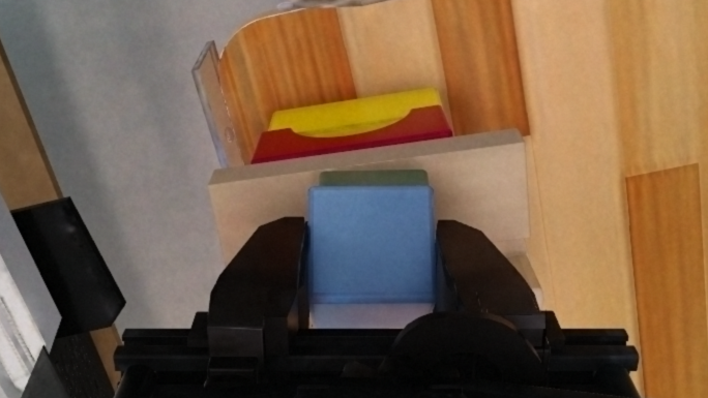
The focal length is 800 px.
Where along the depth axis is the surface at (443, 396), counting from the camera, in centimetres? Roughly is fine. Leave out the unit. 13
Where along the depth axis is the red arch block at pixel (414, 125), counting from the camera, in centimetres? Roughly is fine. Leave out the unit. 24
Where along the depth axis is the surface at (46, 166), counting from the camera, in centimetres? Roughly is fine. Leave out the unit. 69
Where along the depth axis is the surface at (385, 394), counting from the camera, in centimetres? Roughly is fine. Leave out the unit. 13
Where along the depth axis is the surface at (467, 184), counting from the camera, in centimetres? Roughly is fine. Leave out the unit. 22
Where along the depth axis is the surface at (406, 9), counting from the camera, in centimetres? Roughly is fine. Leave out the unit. 28
